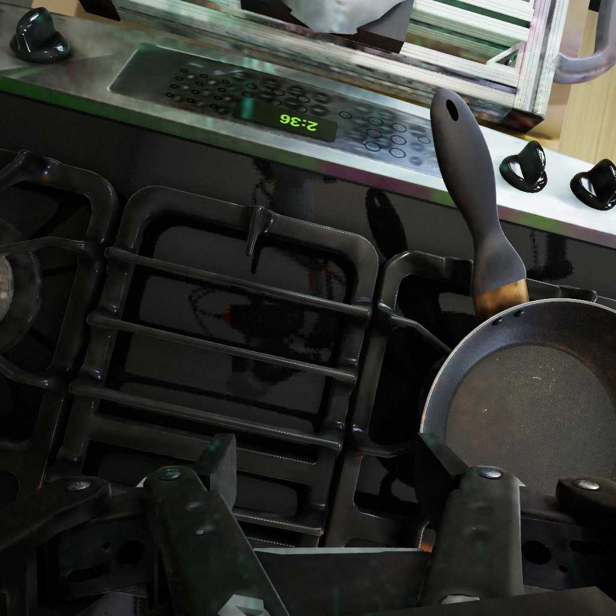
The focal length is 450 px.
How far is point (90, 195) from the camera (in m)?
0.349
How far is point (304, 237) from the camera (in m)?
0.362
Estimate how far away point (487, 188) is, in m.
0.296
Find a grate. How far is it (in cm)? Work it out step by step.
Pixel: (333, 433)
Edges: (90, 334), (349, 401)
Size in the image = √((349 - 90)² + (401 - 334)²) = 268 px
Actual size ≈ 20.8 cm
Depth = focal length × actual size / size in the image = 450 × 20.8 / 268 = 34.9 cm
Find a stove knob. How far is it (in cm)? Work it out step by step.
Pixel: (37, 36)
Edges: (13, 55), (55, 28)
Size in the image = √((55 - 13)² + (55 - 28)²) = 50 px
Actual size ≈ 4.5 cm
Depth = focal length × actual size / size in the image = 450 × 4.5 / 50 = 40.5 cm
